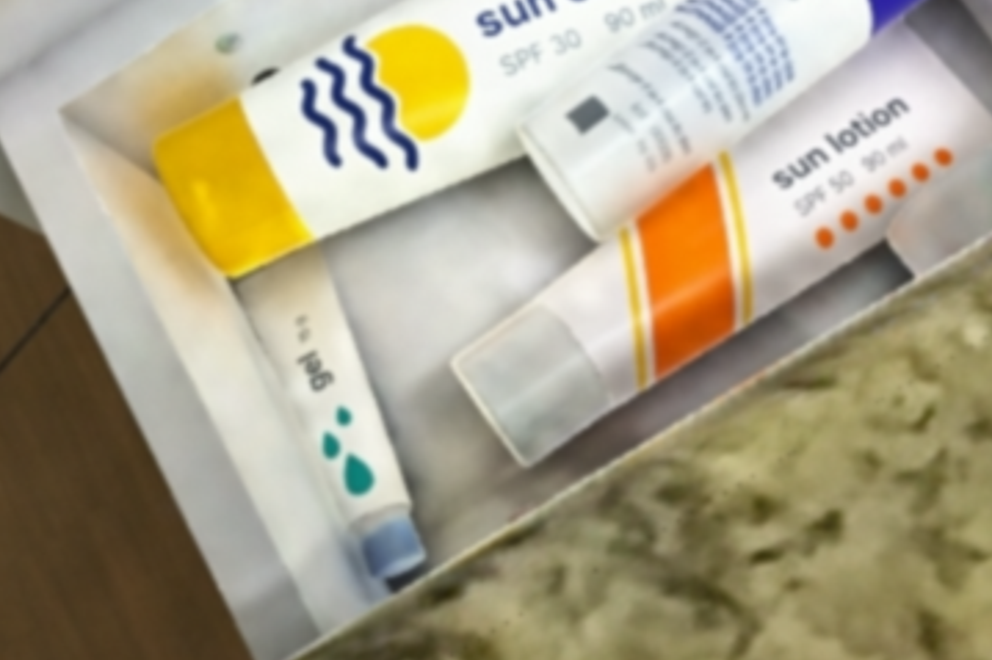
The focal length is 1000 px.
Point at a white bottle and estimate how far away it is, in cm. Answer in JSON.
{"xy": [730, 84], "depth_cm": 23.5}
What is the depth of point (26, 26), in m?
0.234
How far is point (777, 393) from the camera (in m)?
0.136
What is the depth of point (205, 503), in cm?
22.0
